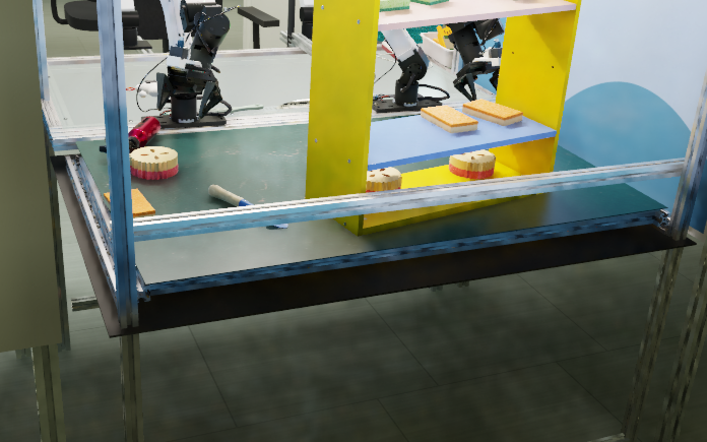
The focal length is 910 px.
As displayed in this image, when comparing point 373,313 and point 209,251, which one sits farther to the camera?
point 373,313

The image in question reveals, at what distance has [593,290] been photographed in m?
3.193

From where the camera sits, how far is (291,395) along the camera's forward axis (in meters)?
2.518

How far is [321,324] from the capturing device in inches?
112.93

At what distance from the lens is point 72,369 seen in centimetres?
256.6

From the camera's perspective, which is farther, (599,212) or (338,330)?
(338,330)

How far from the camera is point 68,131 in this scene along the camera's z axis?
7.014 ft

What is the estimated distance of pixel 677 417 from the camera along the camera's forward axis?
2.241 m

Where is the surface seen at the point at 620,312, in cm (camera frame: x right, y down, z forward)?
(90.1, 30.9, 306.0)

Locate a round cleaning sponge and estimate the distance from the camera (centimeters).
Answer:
(156, 165), 189.2 centimeters

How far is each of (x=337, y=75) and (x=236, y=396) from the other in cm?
115.7

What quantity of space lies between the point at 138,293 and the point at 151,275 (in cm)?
3.6

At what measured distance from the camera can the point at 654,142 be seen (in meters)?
2.053

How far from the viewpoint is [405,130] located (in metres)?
1.851

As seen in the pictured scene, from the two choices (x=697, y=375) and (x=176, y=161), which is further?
(x=697, y=375)

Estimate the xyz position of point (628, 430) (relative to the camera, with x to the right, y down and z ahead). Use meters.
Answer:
(0.666, 0.507, 2.193)

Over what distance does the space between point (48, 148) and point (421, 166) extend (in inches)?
39.85

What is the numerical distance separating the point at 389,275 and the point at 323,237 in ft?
0.493

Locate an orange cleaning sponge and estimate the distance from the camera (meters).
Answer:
(452, 125), 1.845 meters

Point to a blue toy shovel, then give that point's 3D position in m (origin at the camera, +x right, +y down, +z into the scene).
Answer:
(217, 192), at (-0.272, -0.057, 1.821)
